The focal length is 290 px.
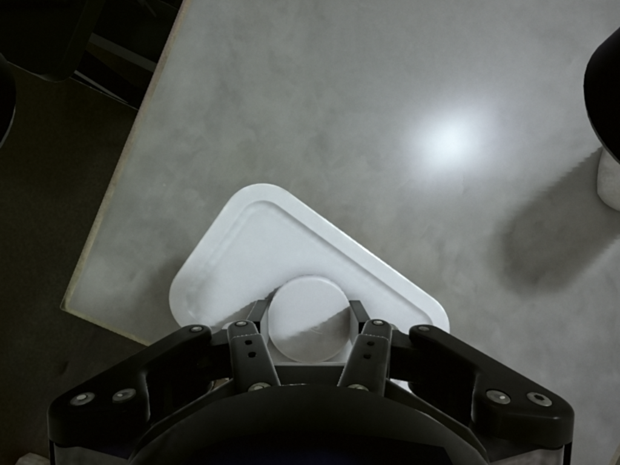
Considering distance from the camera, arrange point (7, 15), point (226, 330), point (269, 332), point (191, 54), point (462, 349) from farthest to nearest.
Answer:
point (7, 15)
point (191, 54)
point (269, 332)
point (226, 330)
point (462, 349)

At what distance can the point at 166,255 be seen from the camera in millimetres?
372

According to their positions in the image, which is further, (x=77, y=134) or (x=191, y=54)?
(x=77, y=134)

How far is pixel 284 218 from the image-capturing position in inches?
6.81

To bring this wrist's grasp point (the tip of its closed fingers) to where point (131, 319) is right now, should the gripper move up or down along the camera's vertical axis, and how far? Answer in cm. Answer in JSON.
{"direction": "down", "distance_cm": 6.4}

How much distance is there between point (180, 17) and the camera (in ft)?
1.169

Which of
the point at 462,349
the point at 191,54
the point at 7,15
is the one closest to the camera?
the point at 462,349

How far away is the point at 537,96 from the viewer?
0.360m

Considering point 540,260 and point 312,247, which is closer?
point 312,247

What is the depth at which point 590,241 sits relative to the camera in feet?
1.210

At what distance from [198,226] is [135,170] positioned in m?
0.107

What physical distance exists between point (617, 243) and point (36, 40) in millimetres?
809

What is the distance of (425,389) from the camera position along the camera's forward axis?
0.119m

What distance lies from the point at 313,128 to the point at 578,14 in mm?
353

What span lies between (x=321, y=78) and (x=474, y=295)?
0.337 meters

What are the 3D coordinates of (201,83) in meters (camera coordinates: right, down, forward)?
(-0.135, -0.186, 0.360)

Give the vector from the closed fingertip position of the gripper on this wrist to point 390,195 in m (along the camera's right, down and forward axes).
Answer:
(0.102, -0.096, 0.189)

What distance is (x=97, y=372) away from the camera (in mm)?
1157

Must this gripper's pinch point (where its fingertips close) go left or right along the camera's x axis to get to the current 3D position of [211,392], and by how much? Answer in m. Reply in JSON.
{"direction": "left", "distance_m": 0.029}

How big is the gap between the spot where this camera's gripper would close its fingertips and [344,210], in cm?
21.1

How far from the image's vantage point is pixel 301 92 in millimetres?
361

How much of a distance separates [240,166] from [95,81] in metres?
0.797

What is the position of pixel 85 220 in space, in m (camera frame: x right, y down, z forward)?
(-0.875, -0.046, 1.126)

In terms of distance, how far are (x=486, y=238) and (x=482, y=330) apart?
0.120m

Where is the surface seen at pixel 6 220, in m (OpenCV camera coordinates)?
(-1.183, -0.046, 1.127)

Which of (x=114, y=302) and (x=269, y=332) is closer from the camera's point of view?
(x=269, y=332)

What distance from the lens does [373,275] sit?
174mm
